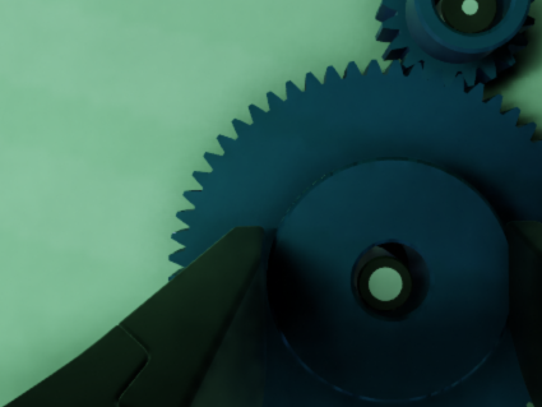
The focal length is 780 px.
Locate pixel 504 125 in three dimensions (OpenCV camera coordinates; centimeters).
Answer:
(3.4, -1.1, 11.4)

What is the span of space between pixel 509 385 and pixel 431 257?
0.086ft

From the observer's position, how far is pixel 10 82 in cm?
12.7

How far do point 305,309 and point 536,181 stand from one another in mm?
40

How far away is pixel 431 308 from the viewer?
0.105m

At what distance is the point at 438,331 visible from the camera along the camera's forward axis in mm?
105

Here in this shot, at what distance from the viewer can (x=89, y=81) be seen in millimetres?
127

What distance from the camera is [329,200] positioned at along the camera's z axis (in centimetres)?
10.5

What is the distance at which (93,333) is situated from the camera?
0.419 feet

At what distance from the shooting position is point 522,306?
0.324ft

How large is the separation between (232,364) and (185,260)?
4.0 centimetres

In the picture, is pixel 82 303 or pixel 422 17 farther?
pixel 82 303

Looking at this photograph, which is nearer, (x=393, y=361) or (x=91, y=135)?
(x=393, y=361)

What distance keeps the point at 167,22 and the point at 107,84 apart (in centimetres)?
1.4

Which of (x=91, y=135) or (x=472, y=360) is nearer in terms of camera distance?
(x=472, y=360)

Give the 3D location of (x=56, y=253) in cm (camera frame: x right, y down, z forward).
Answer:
(-3.4, 0.8, 12.8)

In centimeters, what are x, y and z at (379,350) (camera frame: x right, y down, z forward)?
(1.5, 2.0, 10.5)

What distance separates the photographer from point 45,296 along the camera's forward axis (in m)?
0.128

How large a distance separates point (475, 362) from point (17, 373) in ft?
0.238

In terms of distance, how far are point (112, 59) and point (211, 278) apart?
0.178ft

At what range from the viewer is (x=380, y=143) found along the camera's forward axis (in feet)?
0.377
